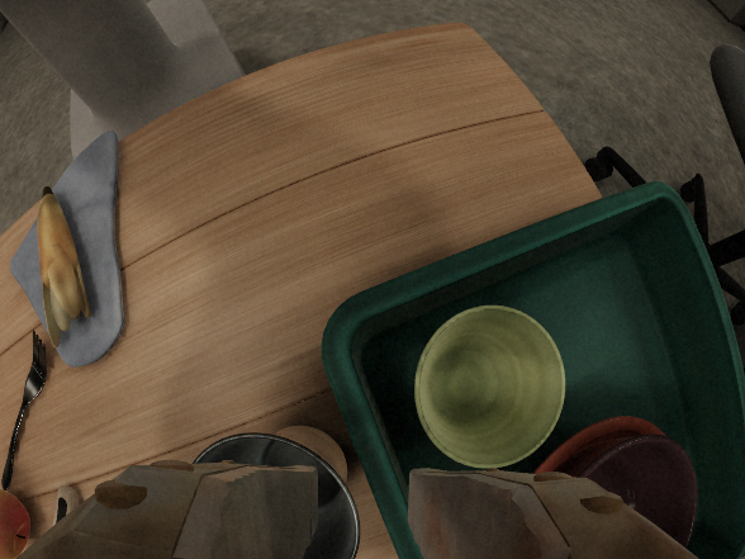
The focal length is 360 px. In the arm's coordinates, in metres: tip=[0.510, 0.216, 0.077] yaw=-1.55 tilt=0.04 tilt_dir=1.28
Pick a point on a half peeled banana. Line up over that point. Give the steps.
Half peeled banana: pixel (57, 251)
Going straight down, the gripper lands at: (364, 453)
Offset right in the picture ≈ -0.248 m
Offset up in the picture ≈ 0.126 m
Picture right, in the arm's axes = (cos(yaw), sin(yaw)) = (cos(-1.55), sin(-1.55)) = (0.021, -1.000)
Picture up, in the arm's axes = (-sin(yaw), cos(yaw)) = (1.000, 0.021)
Move = offset right × picture right + offset up × picture up = -0.248 × (0.021, -1.000) + 0.126 × (1.000, 0.021) = (0.121, 0.251) m
New position = tip + move = (0.510, 0.216) + (0.121, 0.251) = (0.631, 0.467) m
Length of the move = √(0.121² + 0.251²) = 0.279 m
Lined up before moving (within 0.02 m)? 0.279 ≥ 0.02, so no
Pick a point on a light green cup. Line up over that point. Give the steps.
Light green cup: pixel (484, 363)
Going straight down, the gripper lands at: (364, 453)
Offset right in the picture ≈ 0.078 m
Offset up in the picture ≈ 0.042 m
Picture right, in the arm's axes = (cos(yaw), sin(yaw)) = (cos(-1.55), sin(-1.55)) = (0.021, -1.000)
Picture up, in the arm's axes = (-sin(yaw), cos(yaw)) = (1.000, 0.021)
Move = offset right × picture right + offset up × picture up = 0.078 × (0.021, -1.000) + 0.042 × (1.000, 0.021) = (0.044, -0.077) m
New position = tip + move = (0.510, 0.216) + (0.044, -0.077) = (0.554, 0.139) m
Length of the move = √(0.044² + (-0.077)²) = 0.089 m
Lined up before moving (within 0.02 m)? 0.089 ≥ 0.02, so no
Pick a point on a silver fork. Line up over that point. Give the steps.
Silver fork: pixel (38, 370)
Going straight down, the gripper lands at: (364, 453)
Offset right in the picture ≈ -0.301 m
Offset up in the picture ≈ 0.028 m
Picture right, in the arm's axes = (cos(yaw), sin(yaw)) = (cos(-1.55), sin(-1.55)) = (0.021, -1.000)
Picture up, in the arm's axes = (-sin(yaw), cos(yaw)) = (1.000, 0.021)
Move = offset right × picture right + offset up × picture up = -0.301 × (0.021, -1.000) + 0.028 × (1.000, 0.021) = (0.022, 0.302) m
New position = tip + move = (0.510, 0.216) + (0.022, 0.302) = (0.532, 0.518) m
Length of the move = √(0.022² + 0.302²) = 0.303 m
Lined up before moving (within 0.02 m)? 0.303 ≥ 0.02, so no
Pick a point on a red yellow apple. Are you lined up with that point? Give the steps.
Red yellow apple: pixel (4, 514)
Going straight down, the gripper lands at: (364, 453)
Offset right in the picture ≈ -0.327 m
Offset up in the picture ≈ -0.109 m
Picture right, in the arm's axes = (cos(yaw), sin(yaw)) = (cos(-1.55), sin(-1.55)) = (0.021, -1.000)
Picture up, in the arm's axes = (-sin(yaw), cos(yaw)) = (1.000, 0.021)
Move = offset right × picture right + offset up × picture up = -0.327 × (0.021, -1.000) + (-0.109) × (1.000, 0.021) = (-0.116, 0.325) m
New position = tip + move = (0.510, 0.216) + (-0.116, 0.325) = (0.394, 0.541) m
Length of the move = √((-0.116)² + 0.325²) = 0.345 m
Lined up (within 0.02 m)? 0.345 ≥ 0.02, so no
